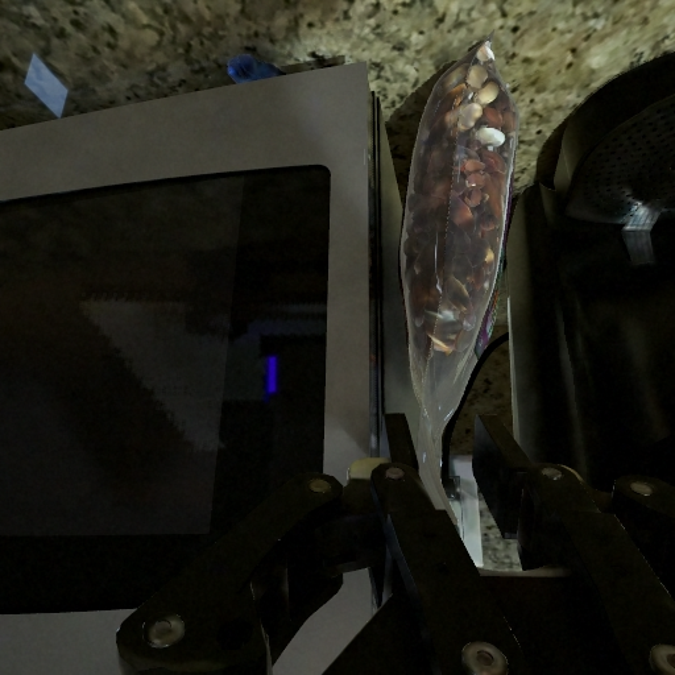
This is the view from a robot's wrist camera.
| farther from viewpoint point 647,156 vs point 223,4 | point 647,156 |
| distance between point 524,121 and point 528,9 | 7 cm |
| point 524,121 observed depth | 31 cm |
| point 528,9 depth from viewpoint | 25 cm |
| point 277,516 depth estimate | 11 cm |
